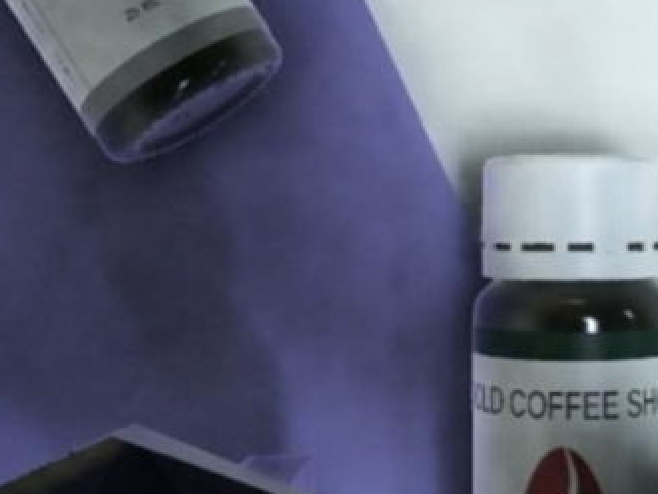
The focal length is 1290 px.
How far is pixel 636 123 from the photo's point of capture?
16.0cm

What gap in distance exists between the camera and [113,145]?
14.9 centimetres

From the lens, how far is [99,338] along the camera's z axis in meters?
0.17

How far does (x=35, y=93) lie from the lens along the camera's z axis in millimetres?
170

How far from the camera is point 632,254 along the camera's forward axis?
139 millimetres

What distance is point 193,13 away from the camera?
14.4 cm

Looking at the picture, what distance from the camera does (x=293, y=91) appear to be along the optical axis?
164mm

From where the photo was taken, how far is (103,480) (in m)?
0.02

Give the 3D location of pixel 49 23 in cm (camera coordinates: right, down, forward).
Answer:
(-3.1, -2.5, 14.7)

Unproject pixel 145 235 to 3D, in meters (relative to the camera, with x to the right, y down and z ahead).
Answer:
(-0.023, -0.002, 0.168)

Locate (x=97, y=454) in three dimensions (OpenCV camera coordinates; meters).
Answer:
(-0.003, 0.003, 0.019)

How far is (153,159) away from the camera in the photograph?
0.549 ft
